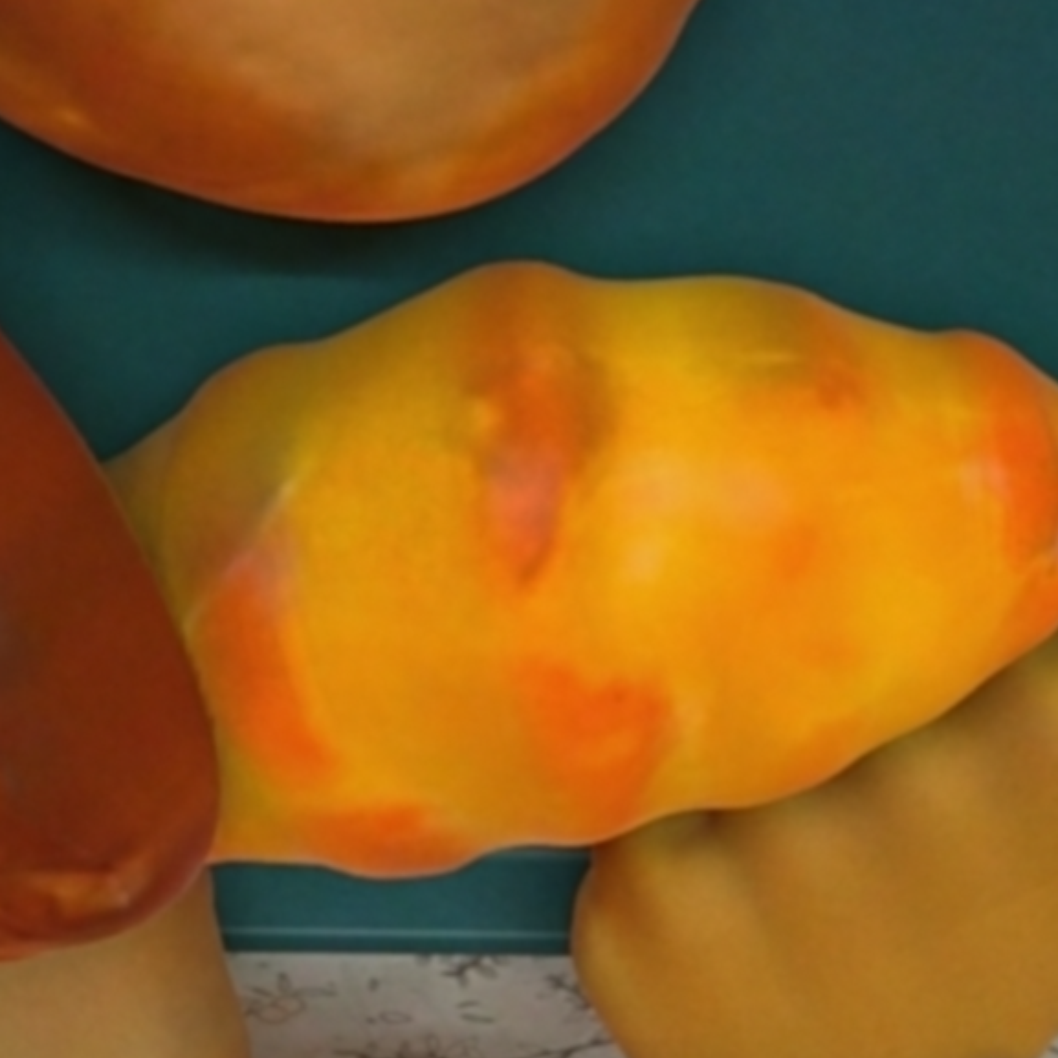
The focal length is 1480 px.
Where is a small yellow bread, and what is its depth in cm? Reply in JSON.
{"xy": [396, 639], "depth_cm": 14.0}
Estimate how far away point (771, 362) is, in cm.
14.0
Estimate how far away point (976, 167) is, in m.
0.158
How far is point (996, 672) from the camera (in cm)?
16.9
